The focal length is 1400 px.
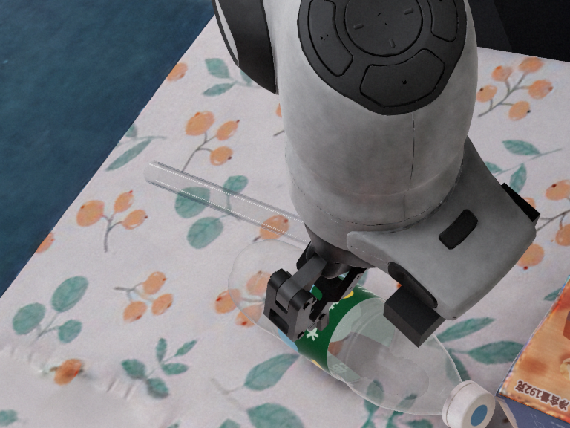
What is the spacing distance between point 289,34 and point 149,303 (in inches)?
22.37

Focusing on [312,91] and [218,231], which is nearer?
[312,91]

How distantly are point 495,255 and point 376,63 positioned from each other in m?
0.17

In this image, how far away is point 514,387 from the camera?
2.872 feet

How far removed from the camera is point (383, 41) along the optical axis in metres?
0.56

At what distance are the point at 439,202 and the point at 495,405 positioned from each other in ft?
0.96

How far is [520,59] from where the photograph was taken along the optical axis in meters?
1.12

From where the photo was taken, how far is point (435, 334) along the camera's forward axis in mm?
985

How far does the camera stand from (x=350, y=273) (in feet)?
2.62

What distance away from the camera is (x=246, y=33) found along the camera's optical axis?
2.051ft

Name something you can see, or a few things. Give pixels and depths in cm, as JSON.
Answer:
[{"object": "glass tube", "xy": [217, 194], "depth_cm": 112.9}]

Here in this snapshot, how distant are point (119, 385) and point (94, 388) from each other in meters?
0.02

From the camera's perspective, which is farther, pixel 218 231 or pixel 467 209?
pixel 218 231

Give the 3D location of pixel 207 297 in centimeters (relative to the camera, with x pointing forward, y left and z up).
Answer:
(109.0, 6.0, -6.5)

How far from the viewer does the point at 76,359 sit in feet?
3.62

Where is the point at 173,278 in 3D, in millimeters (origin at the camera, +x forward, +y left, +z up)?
(1120, 89, -51)

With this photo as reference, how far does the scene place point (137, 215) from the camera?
1.18m

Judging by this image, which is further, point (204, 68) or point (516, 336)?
point (204, 68)
